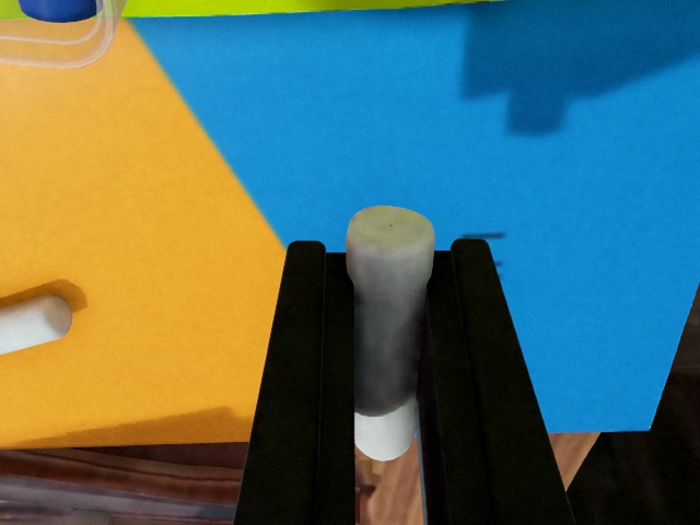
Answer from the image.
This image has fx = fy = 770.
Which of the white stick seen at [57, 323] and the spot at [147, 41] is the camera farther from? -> the white stick seen at [57, 323]
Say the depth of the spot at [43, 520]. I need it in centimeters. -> 20 cm
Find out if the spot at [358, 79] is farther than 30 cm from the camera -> no
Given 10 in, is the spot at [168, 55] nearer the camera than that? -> yes
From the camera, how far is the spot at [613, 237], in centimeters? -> 15 cm
